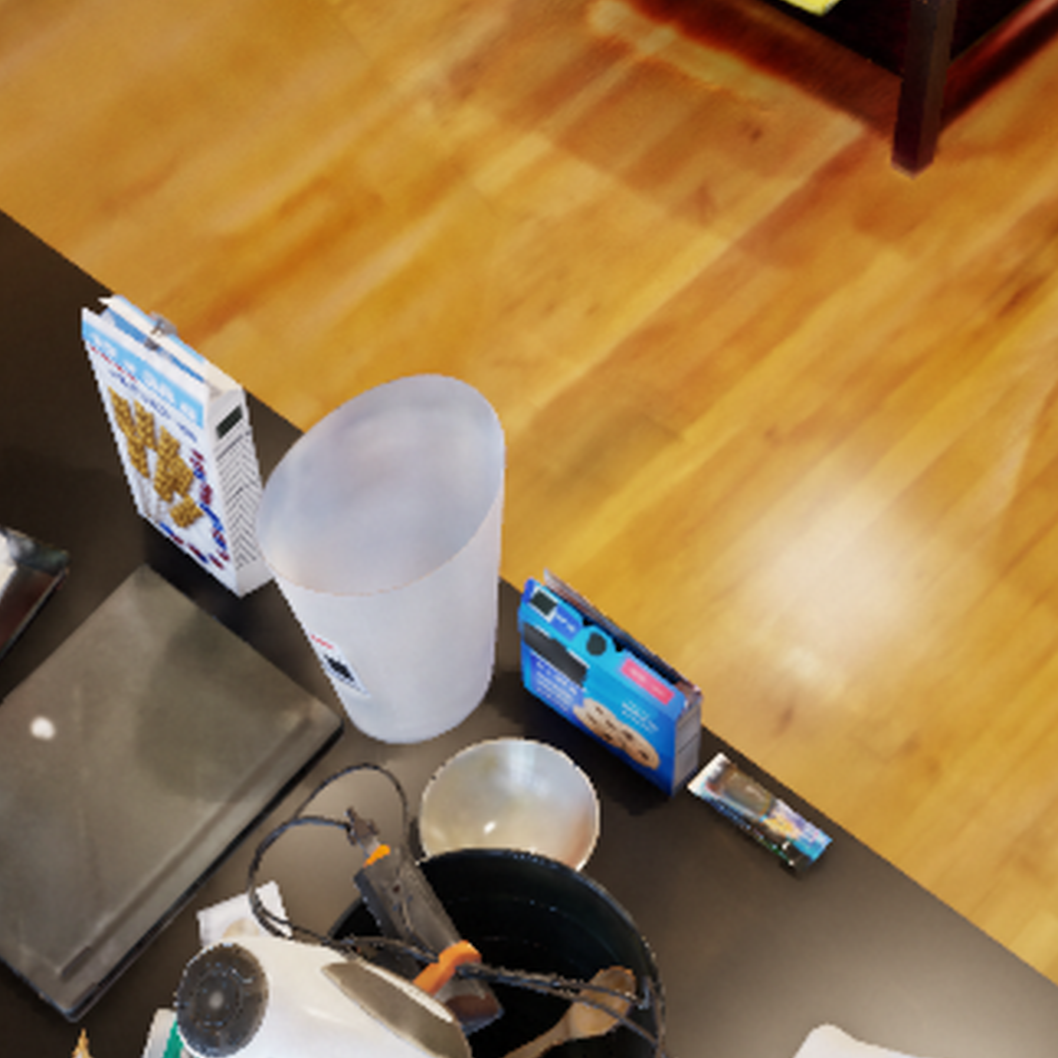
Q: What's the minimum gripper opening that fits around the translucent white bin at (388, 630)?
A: 0.21 m
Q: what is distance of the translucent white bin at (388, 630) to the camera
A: 1.78 m
